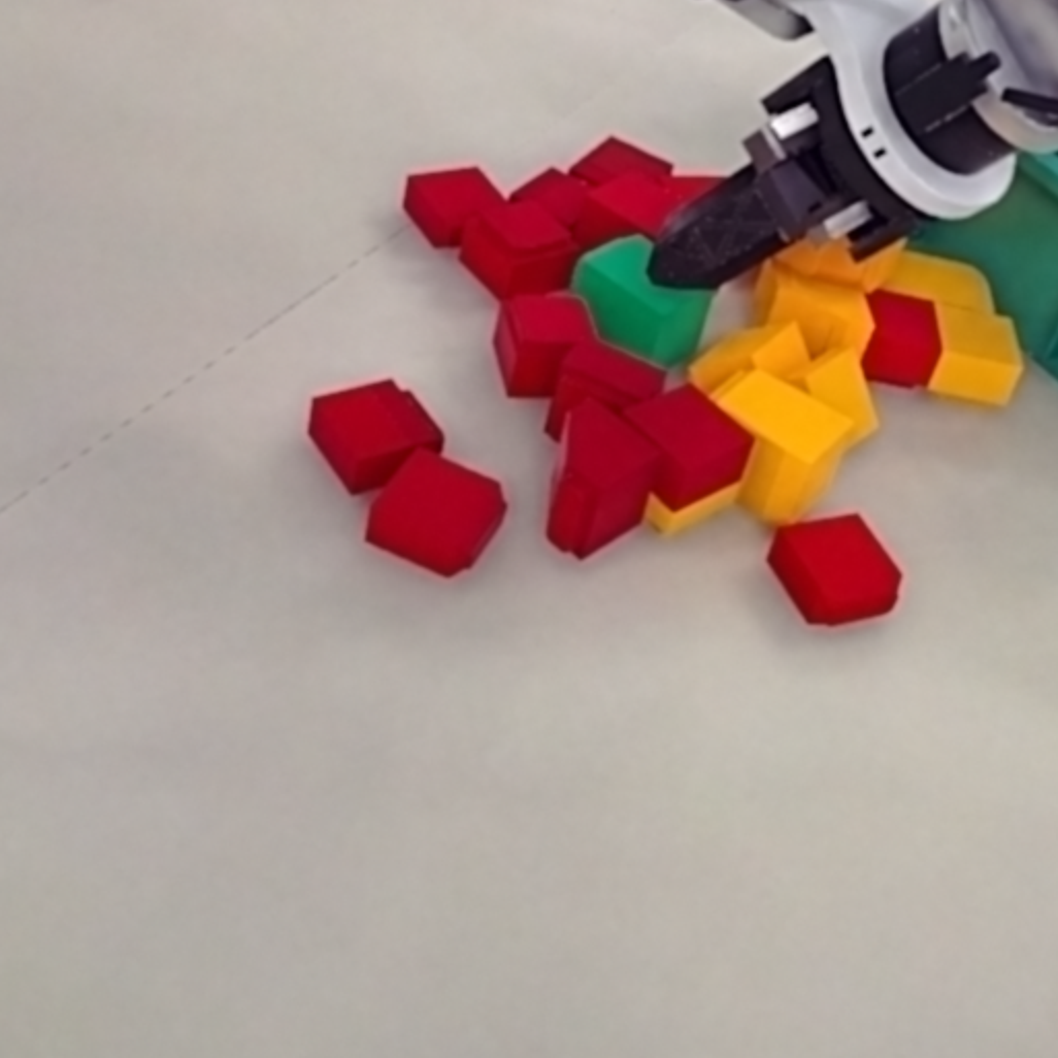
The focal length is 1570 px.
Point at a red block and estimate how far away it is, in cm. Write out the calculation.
Location: (586, 518)
Endpoints: (579, 558), (619, 418)
Size in pixels = sqrt((619 - 579)**2 + (558 - 418)**2) = 146 px
Physical size ~ 4.6 cm
Depth = focal length * physical size / size in pixels = 1570 * 4.6 / 146 = 49.5 cm
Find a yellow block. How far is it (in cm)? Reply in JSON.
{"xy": [972, 337], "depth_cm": 60.2}
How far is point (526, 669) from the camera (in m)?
0.45
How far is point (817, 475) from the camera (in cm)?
52.3
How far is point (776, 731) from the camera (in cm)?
45.6
